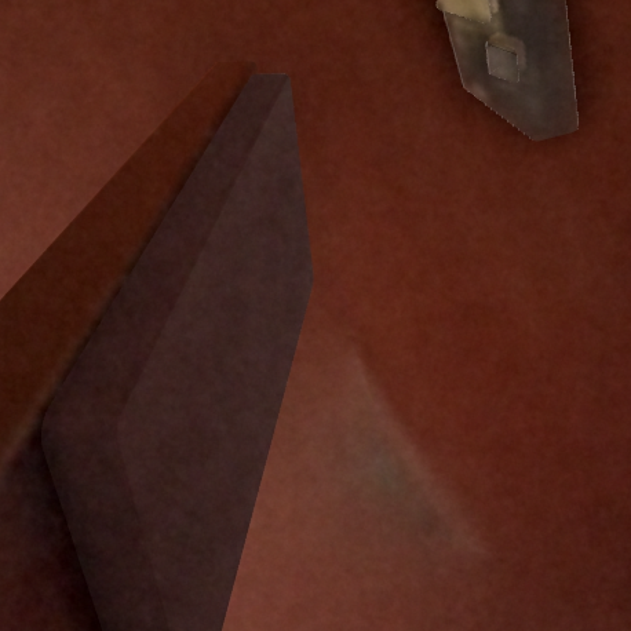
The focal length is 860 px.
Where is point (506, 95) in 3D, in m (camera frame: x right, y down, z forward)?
(0.025, -0.029, 0.109)

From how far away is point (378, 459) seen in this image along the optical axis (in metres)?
0.153

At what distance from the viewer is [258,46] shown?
113mm

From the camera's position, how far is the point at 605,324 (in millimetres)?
131

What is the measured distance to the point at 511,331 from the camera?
13.4 centimetres

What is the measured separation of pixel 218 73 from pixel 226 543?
3.6 centimetres

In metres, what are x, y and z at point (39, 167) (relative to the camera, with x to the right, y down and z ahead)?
(-0.038, -0.021, 0.128)

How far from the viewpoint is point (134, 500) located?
41 mm

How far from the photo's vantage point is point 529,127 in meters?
0.111

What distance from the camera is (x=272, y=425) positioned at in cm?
6.7

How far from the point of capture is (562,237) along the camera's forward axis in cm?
12.3

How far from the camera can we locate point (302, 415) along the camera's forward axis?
0.490 feet

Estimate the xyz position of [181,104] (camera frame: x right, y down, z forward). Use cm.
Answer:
(-1.0, -1.6, 6.6)
